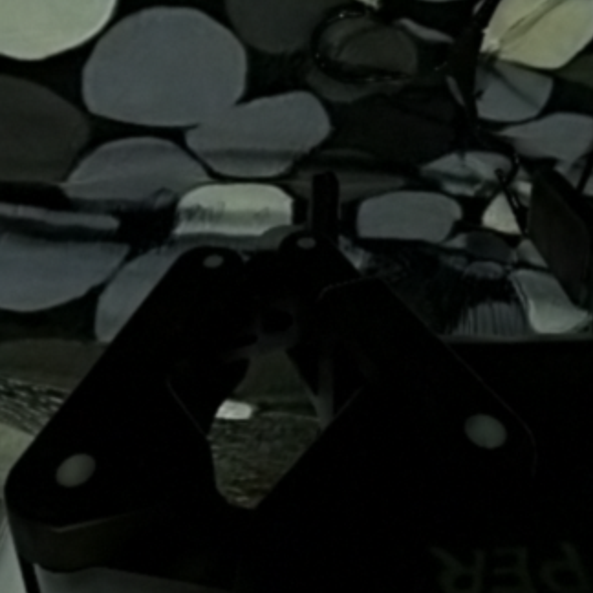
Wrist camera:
The point at (x=575, y=222) is at a depth of 13.2 cm.
From the viewpoint of this photo, the point at (x=180, y=59) is 32.5 cm away.
Seen from the camera, the point at (x=328, y=253) lies at a depth of 11.7 cm.
The range from the camera to the point at (x=374, y=70) is 38.1 cm.
Measured from the camera, the point at (x=222, y=211) is 47.7 cm away.
The point at (x=348, y=196) is at a depth of 49.7 cm.
In camera coordinates, the point at (x=363, y=238) has a depth of 52.5 cm.
